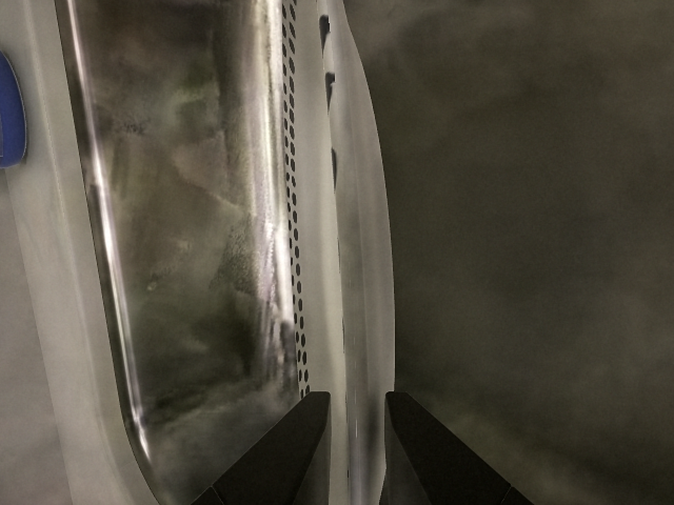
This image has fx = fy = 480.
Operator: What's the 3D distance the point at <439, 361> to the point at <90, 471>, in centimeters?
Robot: 24.4 cm
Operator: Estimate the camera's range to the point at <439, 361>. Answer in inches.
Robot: 11.0 in
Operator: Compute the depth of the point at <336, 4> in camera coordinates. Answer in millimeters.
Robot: 85 mm
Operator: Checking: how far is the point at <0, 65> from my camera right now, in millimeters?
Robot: 249 mm
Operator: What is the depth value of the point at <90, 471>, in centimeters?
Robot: 32.4 cm
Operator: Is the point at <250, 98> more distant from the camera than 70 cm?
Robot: no
